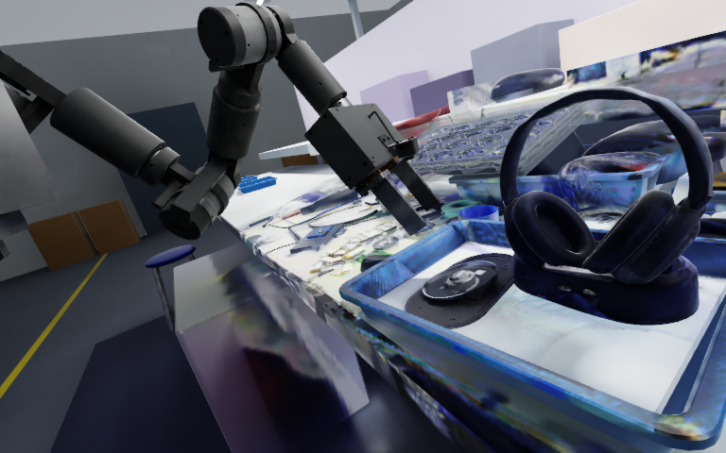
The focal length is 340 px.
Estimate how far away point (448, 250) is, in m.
0.542
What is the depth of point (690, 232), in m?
0.268
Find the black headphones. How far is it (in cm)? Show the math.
Pixel: (649, 229)
Opposite edges: (591, 271), (624, 87)
Apparent span = √((624 − 591)² + (271 − 87)²) = 187 px
Actual span ≈ 16.0 cm
Distance = focal length × actual span / apparent span = 340 × 16.0 / 187 = 29.1 cm
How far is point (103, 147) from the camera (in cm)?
48.3
